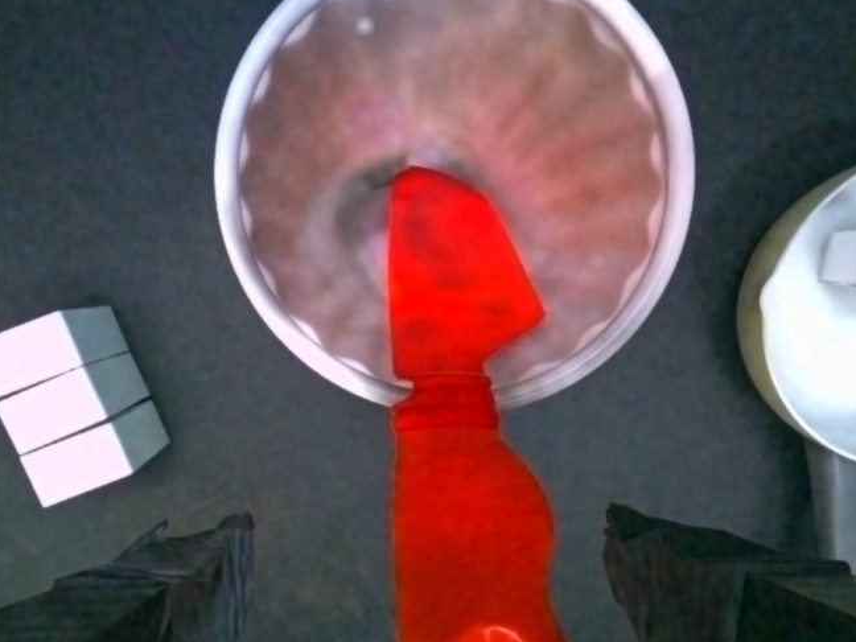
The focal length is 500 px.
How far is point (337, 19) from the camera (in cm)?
11.1
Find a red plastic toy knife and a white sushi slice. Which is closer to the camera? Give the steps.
Red plastic toy knife: pixel (448, 498), depth: about 9.1 cm
White sushi slice: pixel (42, 426), depth: about 18.5 cm
Depths: 9.1 < 18.5
Answer: red plastic toy knife
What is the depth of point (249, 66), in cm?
10.3
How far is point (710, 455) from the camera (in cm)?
22.4
